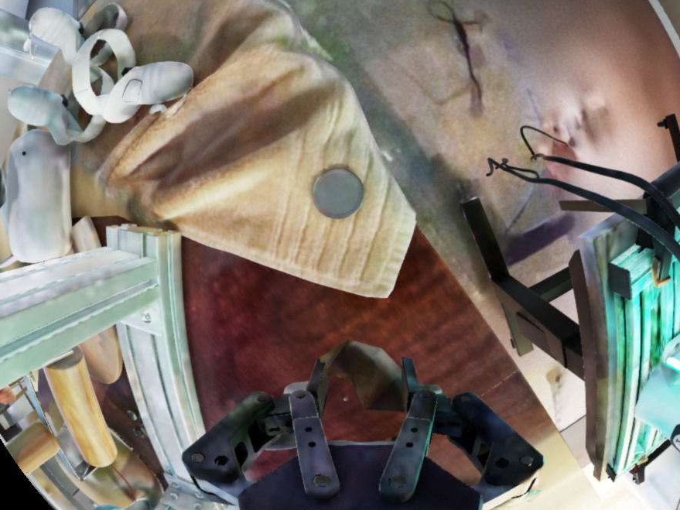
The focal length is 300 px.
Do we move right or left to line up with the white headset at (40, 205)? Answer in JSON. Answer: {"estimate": "left"}
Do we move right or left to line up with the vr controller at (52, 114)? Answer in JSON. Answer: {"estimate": "left"}
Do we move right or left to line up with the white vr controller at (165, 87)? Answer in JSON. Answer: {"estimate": "left"}
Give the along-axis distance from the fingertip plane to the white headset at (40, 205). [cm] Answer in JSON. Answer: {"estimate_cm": 3}
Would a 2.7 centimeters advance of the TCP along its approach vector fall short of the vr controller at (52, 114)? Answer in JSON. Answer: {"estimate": false}
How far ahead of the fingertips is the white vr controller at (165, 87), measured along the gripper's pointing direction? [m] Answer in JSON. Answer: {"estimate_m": 0.05}
